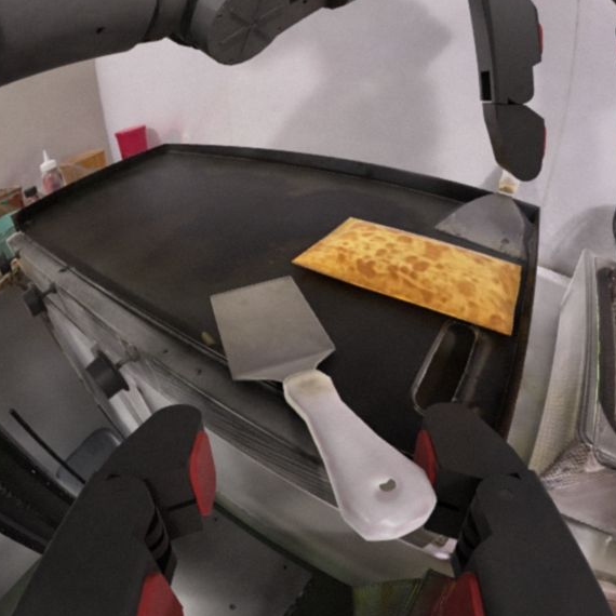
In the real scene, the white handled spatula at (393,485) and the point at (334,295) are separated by 0.21 m, point to point.
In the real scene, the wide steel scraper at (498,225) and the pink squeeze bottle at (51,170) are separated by 0.97 m, point to point.
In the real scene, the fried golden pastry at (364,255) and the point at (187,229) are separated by 0.24 m, point to point.
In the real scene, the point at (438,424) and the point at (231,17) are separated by 0.29 m, point to point.
